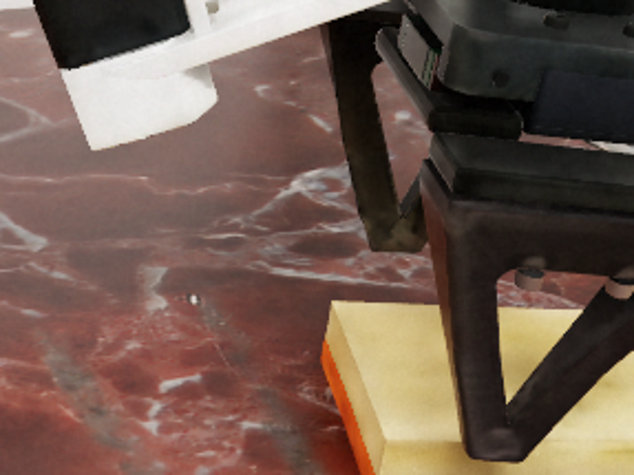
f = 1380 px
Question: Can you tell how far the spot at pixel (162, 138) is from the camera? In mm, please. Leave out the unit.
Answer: 542

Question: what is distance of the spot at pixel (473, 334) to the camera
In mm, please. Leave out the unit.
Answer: 293

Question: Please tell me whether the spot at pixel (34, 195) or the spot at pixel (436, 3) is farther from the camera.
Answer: spot at pixel (34, 195)

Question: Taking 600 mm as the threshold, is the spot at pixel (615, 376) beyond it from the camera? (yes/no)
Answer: No.

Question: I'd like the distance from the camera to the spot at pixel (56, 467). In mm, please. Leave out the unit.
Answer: 340

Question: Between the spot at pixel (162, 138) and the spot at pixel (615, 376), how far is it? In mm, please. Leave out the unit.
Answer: 230

